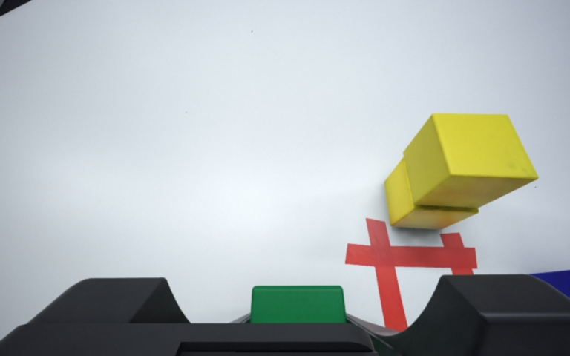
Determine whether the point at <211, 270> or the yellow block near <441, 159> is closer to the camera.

yellow block near <441, 159>

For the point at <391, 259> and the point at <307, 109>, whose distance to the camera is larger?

point at <307, 109>

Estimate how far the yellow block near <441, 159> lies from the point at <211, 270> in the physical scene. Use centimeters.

20.1

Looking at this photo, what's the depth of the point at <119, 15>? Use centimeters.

41.5

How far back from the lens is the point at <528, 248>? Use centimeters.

20.6

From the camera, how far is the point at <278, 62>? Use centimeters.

33.8

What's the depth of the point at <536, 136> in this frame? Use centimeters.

26.1

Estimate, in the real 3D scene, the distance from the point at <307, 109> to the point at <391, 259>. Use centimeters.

19.7

